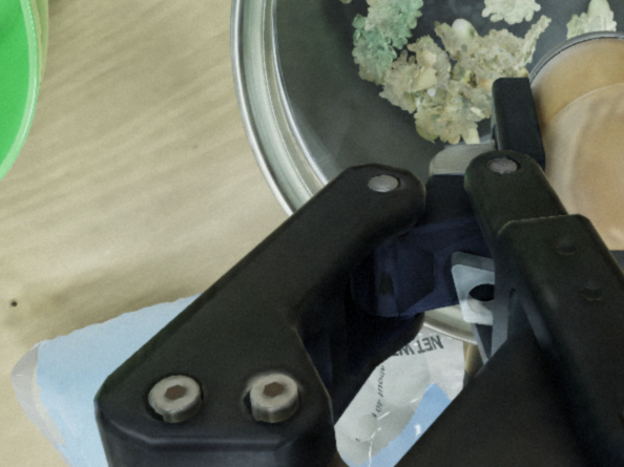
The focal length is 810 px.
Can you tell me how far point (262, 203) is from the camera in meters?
0.334

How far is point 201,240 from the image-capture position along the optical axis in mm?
350

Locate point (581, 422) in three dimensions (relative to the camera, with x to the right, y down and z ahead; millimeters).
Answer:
(26, 18, 76)

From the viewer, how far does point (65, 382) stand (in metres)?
0.350

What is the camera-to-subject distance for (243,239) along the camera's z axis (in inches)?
13.61

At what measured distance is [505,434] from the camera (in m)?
0.081

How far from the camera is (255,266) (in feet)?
0.344

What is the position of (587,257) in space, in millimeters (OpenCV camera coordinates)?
(32, 3, 93)

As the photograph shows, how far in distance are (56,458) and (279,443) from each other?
390mm

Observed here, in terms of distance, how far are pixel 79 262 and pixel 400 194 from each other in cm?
27.4

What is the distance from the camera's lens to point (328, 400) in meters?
0.087

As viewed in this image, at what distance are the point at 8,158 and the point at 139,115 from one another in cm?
7.1

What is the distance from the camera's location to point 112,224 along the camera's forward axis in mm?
353

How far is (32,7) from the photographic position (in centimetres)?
22.9

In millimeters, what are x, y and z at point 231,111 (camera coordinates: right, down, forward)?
(-29, -46, 313)

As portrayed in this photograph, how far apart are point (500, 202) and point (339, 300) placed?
27 millimetres
